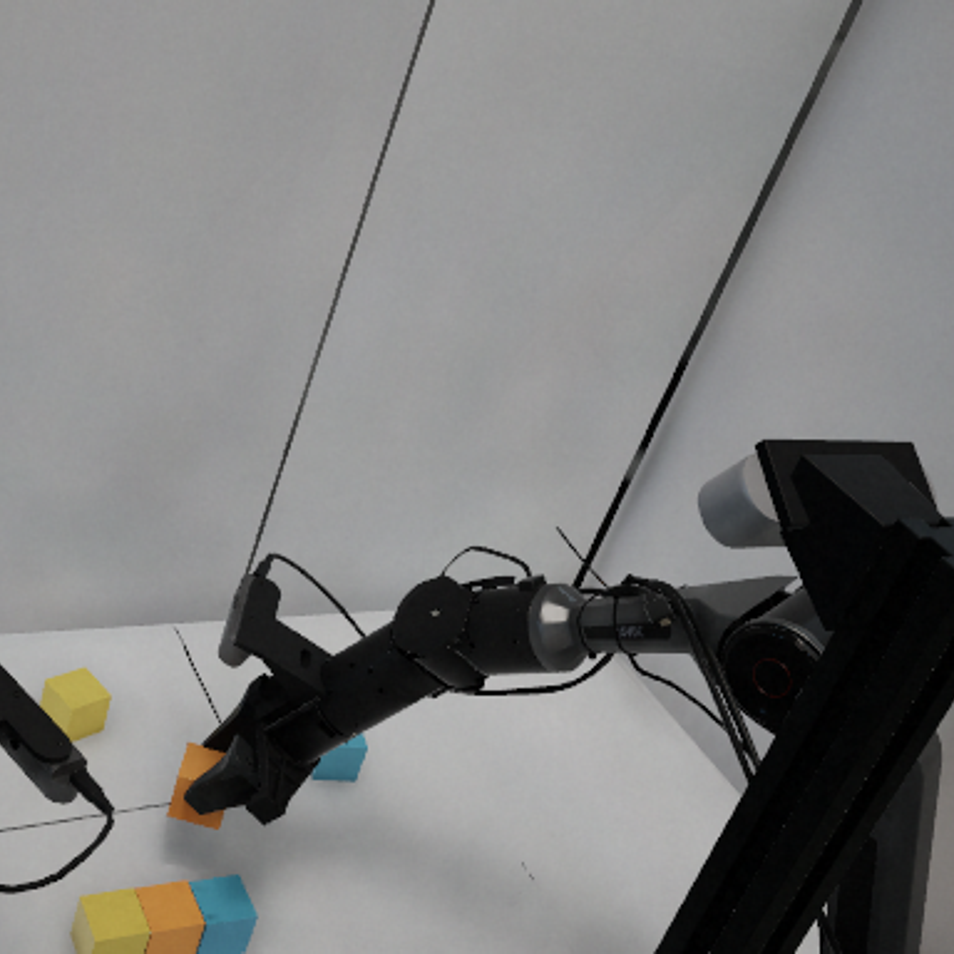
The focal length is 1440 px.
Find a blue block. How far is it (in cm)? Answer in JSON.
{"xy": [234, 903], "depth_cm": 103.9}
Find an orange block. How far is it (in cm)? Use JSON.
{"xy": [197, 763], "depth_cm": 105.7}
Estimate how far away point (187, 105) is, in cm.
103.8
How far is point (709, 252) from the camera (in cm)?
134.4
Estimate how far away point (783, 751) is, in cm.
47.4
